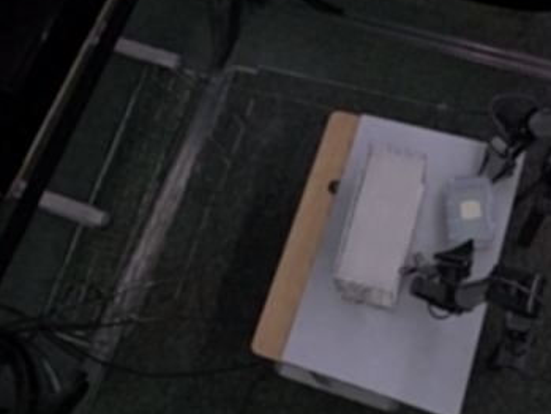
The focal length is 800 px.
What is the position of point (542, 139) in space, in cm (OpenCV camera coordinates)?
(100.8, -25.4, 301.4)

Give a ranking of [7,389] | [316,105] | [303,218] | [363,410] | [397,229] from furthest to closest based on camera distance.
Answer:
[316,105]
[7,389]
[363,410]
[303,218]
[397,229]

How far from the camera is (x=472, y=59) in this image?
3161 mm

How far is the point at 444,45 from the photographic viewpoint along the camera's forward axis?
3180 mm

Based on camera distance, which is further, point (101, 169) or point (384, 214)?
point (101, 169)

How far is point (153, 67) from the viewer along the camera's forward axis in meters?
3.364

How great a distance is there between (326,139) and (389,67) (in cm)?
85.1

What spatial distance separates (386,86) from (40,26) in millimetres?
1363

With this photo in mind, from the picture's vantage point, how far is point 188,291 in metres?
3.015

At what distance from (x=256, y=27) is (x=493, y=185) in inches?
56.73

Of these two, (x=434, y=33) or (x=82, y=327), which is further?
(x=434, y=33)

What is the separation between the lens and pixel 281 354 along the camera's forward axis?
7.516 feet

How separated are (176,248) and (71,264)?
0.420m

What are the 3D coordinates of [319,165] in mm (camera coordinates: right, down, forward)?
(137, -130, 2469)

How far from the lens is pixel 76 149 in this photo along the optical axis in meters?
3.285

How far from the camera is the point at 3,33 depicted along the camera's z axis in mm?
2570

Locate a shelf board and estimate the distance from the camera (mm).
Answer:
[397, 198], 2169 mm

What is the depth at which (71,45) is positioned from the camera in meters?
2.574
